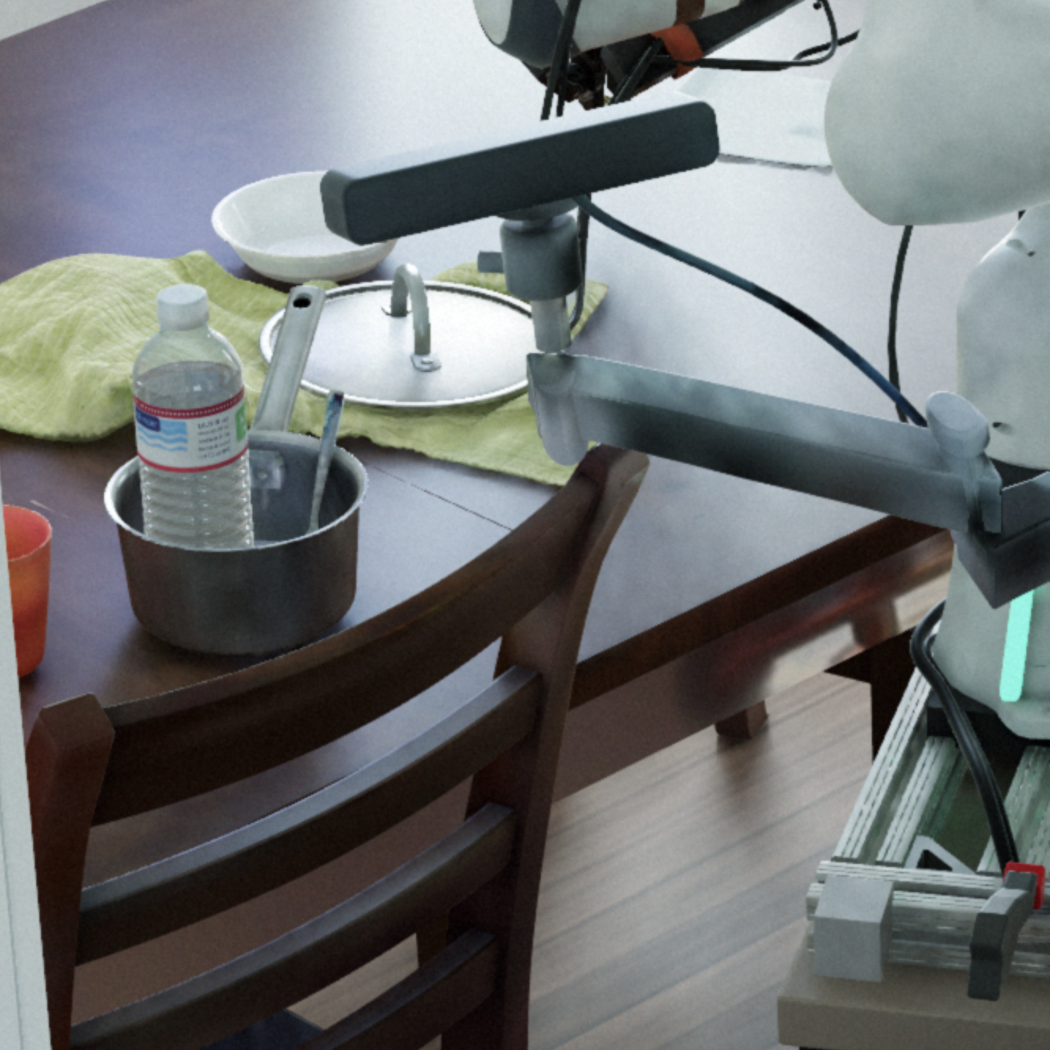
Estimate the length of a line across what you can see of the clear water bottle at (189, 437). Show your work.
Physical span ≈ 6.4 cm
Edge pixels: (137, 441), (247, 434)
Span in pixels = sqrt((247 - 137)^2 + (441 - 434)^2) = 110 px
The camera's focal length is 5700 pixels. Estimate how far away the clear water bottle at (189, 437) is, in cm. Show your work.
Distance from the camera = focal length * physical span / span in pixels = 5700 * 6.4 / 110 = 331.6 cm
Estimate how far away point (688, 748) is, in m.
4.69
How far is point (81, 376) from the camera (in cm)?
358.7
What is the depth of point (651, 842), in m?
4.56
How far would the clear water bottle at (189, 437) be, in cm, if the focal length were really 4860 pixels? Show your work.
Distance from the camera = focal length * physical span / span in pixels = 4860 * 6.4 / 110 = 282.8 cm
